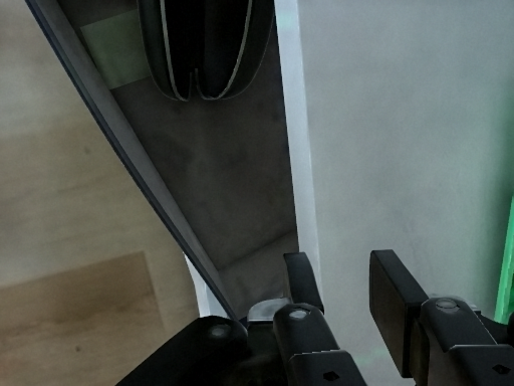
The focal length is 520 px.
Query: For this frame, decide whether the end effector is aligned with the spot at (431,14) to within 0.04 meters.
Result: No
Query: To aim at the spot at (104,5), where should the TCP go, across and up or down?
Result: Left 0.131 meters; up 0.099 meters
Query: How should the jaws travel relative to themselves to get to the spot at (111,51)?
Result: Left 0.129 meters; up 0.066 meters; forward 0.261 meters
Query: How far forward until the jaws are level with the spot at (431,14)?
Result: 0.093 meters
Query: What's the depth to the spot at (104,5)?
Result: 0.385 meters
